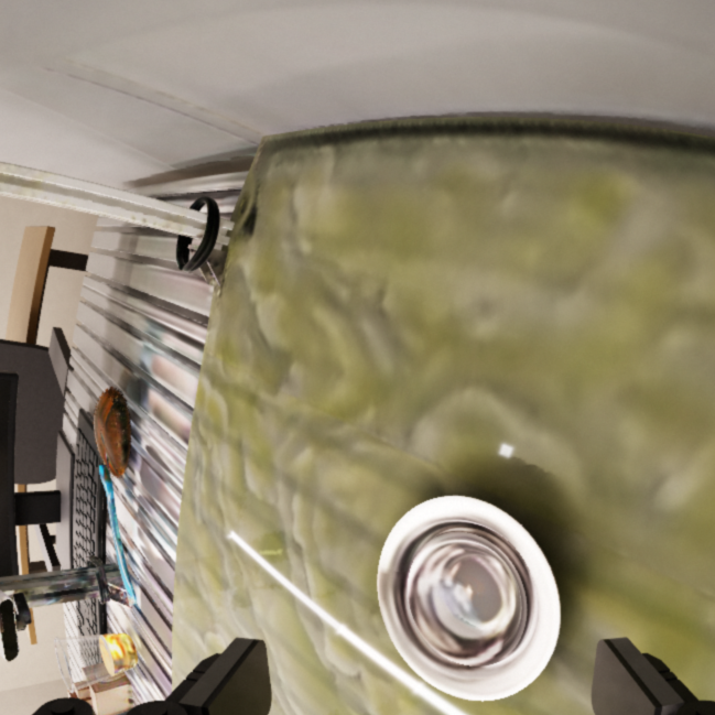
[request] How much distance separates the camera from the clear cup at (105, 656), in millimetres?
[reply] 497 millimetres
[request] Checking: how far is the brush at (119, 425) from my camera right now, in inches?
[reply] 20.0 inches
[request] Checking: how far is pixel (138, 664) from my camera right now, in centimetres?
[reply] 54.0 centimetres
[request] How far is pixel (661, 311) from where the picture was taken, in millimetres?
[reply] 182 millimetres
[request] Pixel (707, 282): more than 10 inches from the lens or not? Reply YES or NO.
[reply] NO
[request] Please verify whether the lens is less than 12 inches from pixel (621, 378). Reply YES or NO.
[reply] YES
